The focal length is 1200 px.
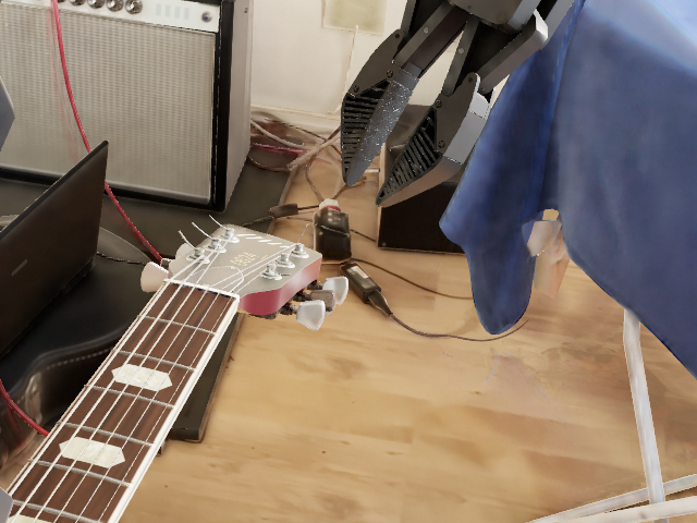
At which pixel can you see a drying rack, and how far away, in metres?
[638, 388], 1.364 metres

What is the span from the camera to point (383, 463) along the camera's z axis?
1841 millimetres

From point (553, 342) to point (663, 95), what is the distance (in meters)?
0.926

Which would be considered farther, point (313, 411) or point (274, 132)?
point (274, 132)

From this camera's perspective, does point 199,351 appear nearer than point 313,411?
Yes

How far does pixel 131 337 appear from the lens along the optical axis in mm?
610

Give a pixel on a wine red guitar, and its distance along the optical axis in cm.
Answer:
[106,460], 52.8 cm

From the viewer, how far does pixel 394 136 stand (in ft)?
7.684

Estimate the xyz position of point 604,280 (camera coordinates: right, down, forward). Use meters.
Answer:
(0.292, 0.022, 1.369)

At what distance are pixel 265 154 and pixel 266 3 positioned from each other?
30.6cm

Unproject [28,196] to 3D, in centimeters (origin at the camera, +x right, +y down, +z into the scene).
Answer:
(-60.3, -12.2, 227.0)

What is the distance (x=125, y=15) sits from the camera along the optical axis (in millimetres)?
2127

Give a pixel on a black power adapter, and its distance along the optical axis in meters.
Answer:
(364, 283), 2.164 meters

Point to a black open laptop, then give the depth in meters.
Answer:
(47,257), 1.737 meters

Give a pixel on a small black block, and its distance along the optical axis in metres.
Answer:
[326, 221], 2.225 metres

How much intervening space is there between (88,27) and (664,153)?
1.234 m

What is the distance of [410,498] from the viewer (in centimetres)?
178.7

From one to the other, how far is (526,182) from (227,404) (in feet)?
2.244

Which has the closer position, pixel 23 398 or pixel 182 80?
pixel 23 398

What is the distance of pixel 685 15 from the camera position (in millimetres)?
1231

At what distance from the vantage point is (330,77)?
2.532 m

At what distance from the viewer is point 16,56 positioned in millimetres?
2192
